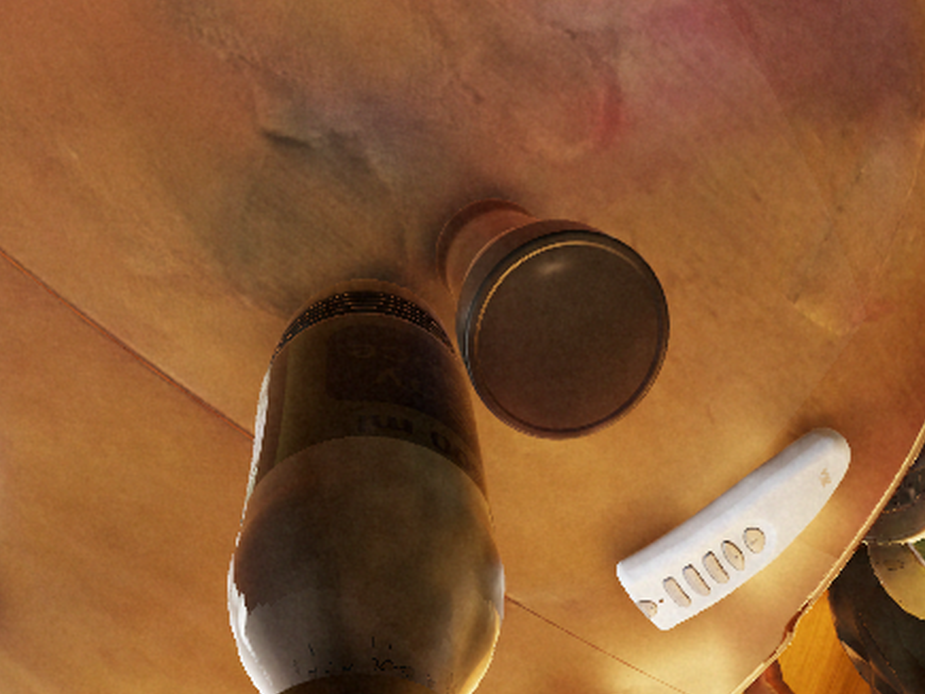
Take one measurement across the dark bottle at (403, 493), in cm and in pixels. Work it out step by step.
Physical span ≈ 5.0 cm
Edges: (249, 485), (488, 498)
Apparent span = √((488 - 249)² + (498 - 485)²) = 239 px
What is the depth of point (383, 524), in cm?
10.7
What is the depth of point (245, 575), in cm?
11.0
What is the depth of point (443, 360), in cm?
19.1
